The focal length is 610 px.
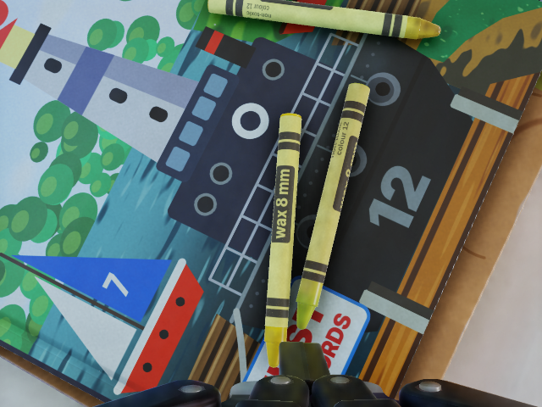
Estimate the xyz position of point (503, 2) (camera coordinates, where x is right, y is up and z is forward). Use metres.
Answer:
(0.088, 0.076, 0.233)

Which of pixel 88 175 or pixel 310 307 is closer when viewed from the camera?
pixel 310 307

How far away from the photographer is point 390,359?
215 millimetres

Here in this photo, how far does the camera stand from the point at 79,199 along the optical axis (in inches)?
9.22

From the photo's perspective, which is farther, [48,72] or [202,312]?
[48,72]

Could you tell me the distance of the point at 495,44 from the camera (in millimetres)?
231

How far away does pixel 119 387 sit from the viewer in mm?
222

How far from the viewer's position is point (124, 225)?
231 mm

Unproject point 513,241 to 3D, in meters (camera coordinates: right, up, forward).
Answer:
(0.111, -0.017, 0.281)

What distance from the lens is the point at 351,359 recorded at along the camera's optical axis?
21.7 centimetres

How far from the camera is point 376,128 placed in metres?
0.23

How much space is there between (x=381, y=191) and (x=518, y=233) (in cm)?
9.4

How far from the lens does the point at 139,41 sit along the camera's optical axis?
0.796 ft

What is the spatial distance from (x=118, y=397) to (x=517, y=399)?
172 mm

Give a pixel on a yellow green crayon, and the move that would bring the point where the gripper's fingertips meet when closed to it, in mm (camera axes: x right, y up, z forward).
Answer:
(324, 245), offset (11, 36, 39)

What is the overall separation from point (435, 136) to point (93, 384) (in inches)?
6.08
